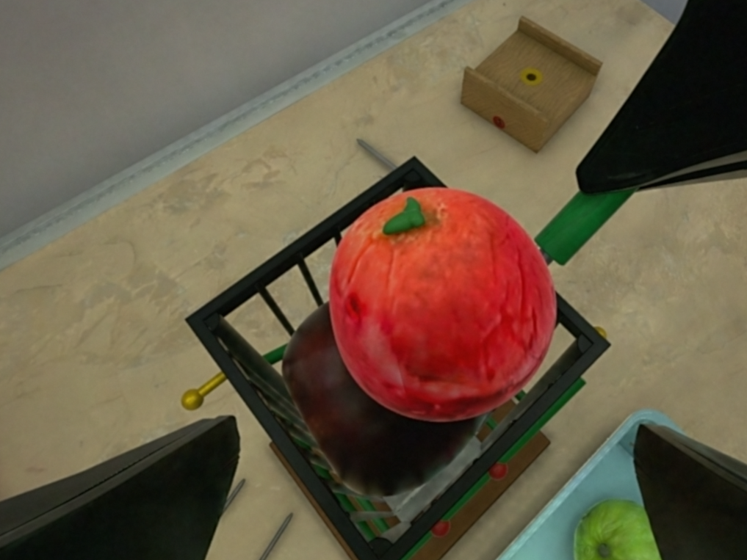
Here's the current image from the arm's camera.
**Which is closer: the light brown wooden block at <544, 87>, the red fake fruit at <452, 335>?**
red fake fruit

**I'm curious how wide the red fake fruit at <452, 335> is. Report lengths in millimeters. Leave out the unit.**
61

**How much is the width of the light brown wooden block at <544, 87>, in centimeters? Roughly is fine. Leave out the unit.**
12

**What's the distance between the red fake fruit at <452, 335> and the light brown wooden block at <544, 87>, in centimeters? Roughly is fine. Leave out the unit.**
51

